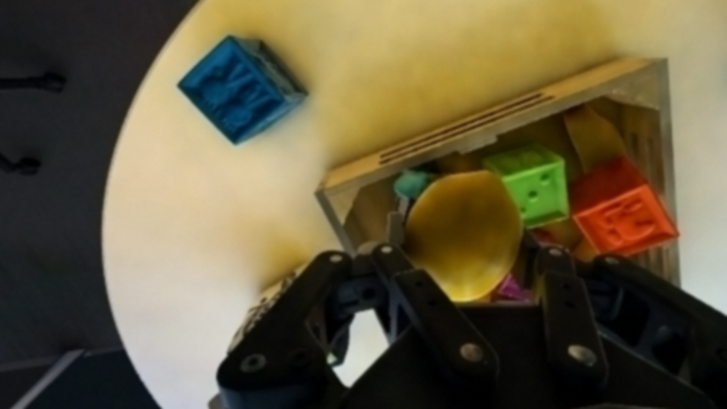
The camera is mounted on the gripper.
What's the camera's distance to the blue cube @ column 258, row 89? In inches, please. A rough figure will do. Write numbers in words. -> Ten inches.
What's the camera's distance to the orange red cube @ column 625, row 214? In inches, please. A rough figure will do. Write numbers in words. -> Nine inches.
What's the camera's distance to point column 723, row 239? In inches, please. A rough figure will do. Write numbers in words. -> Twelve inches.
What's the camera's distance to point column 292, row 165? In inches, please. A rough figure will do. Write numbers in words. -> Thirteen inches.
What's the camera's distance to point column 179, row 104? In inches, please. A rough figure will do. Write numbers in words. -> Twelve inches.
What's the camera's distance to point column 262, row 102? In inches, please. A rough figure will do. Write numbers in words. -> Ten inches.
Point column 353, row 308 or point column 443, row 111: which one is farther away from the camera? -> Point column 443, row 111.
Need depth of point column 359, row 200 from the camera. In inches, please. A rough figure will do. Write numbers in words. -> Thirteen inches.
